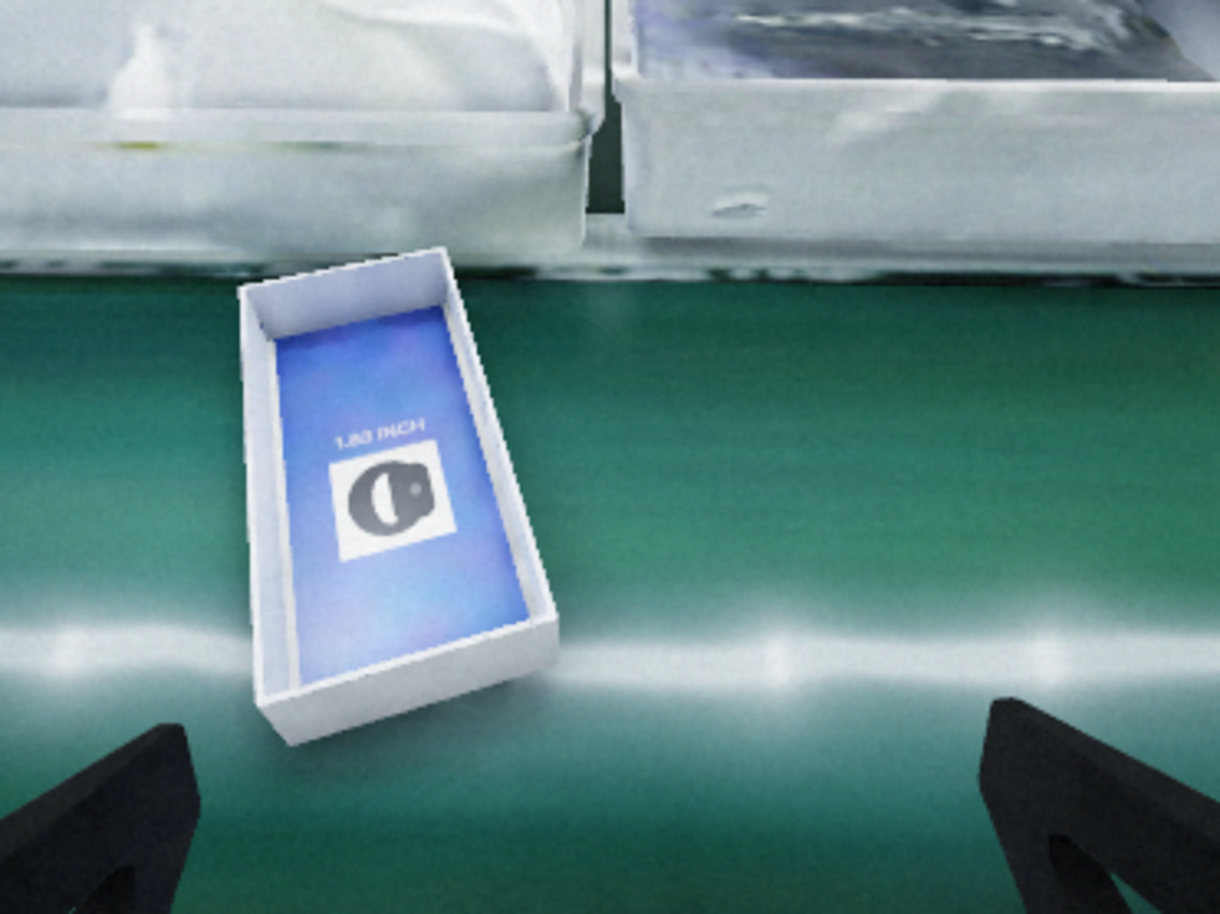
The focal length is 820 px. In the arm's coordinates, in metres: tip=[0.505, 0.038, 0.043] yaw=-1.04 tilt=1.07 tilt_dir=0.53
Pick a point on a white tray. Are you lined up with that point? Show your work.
White tray: pixel (399, 281)
Where the gripper would land if lowered straight down: (589, 902)
Error right in the image ≈ -0.062 m
Error up in the image ≈ 0.185 m
Image right, in the arm's axes = (cos(yaw), sin(yaw)) = (cos(-1.04), sin(-1.04)) = (0.506, -0.862)
Image up, in the arm's axes = (-sin(yaw), cos(yaw)) = (0.862, 0.506)
Move = error right · image right + error up · image up = -0.062 · (0.506, -0.862) + 0.185 · (0.862, 0.506) = (0.128, 0.147) m
Target = tip + move = (0.505, 0.038) + (0.128, 0.147) = (0.633, 0.185) m
Distance to move = √(0.128² + 0.147²) = 0.195 m
Lined up (within 0.02 m)? 0.195 ≥ 0.02, so no
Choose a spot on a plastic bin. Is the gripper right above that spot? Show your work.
Plastic bin: pixel (162, 202)
Where the gripper would land if lowered straight down: (589, 902)
Error right in the image ≈ -0.152 m
Error up in the image ≈ 0.220 m
Image right, in the arm's axes = (cos(yaw), sin(yaw)) = (cos(-1.04), sin(-1.04)) = (0.506, -0.862)
Image up, in the arm's axes = (-sin(yaw), cos(yaw)) = (0.862, 0.506)
Move = error right · image right + error up · image up = -0.152 · (0.506, -0.862) + 0.220 · (0.862, 0.506) = (0.113, 0.242) m
Target = tip + move = (0.505, 0.038) + (0.113, 0.242) = (0.618, 0.280) m
Distance to move = √(0.113² + 0.242²) = 0.267 m
Lined up (within 0.02 m)? 0.267 ≥ 0.02, so no
